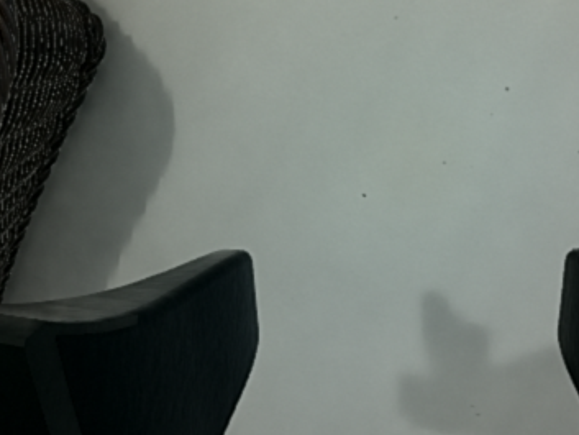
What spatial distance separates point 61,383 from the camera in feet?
0.165

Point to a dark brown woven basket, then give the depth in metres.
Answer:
(30, 84), 0.214 metres

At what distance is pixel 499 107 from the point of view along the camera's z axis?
21.1cm

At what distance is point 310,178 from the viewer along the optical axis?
0.251 metres

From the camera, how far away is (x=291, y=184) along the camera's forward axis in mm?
255

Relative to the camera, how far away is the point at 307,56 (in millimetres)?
232

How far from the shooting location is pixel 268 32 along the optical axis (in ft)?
0.770

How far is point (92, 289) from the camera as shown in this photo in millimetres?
326

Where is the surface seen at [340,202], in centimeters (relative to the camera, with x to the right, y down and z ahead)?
(2.2, -0.6, 25.0)

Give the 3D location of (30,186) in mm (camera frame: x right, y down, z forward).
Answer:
(-143, -14, 300)

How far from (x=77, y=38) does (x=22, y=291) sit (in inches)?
7.38

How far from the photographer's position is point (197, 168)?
270mm
